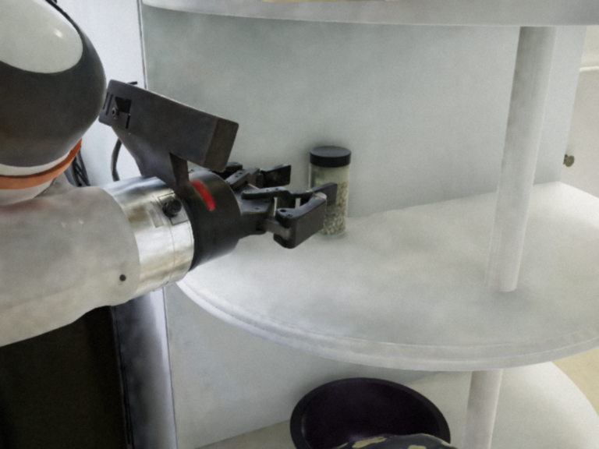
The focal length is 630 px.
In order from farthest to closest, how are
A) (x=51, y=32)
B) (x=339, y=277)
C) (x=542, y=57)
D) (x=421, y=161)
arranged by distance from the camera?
(x=421, y=161) > (x=339, y=277) > (x=542, y=57) > (x=51, y=32)

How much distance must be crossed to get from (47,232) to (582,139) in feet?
4.81

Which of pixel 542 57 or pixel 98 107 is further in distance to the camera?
pixel 542 57

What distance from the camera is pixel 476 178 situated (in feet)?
2.60

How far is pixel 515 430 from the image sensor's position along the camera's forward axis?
2.576 feet

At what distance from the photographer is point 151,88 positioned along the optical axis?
1.902 ft

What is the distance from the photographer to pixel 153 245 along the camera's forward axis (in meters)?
0.43

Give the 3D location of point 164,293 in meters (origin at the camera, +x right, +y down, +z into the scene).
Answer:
(-0.145, 0.074, 0.671)

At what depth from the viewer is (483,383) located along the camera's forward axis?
1.997 feet

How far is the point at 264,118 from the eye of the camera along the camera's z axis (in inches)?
25.15

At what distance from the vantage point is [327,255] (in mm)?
636

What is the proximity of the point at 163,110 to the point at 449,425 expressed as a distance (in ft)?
1.84

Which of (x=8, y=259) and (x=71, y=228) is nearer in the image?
(x=8, y=259)

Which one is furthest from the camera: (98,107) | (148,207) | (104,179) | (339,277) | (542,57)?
(104,179)

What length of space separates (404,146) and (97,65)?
42.7 centimetres

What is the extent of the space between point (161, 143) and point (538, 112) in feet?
0.98

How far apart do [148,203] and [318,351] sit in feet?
0.60

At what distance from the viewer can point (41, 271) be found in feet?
1.23

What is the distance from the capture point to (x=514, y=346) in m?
0.49

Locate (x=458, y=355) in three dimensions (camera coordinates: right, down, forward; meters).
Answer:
(0.123, 0.101, 0.484)

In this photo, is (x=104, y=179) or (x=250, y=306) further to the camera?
(x=104, y=179)

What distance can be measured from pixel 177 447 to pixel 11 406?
0.20 meters

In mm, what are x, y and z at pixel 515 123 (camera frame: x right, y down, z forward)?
(177, -83, 512)
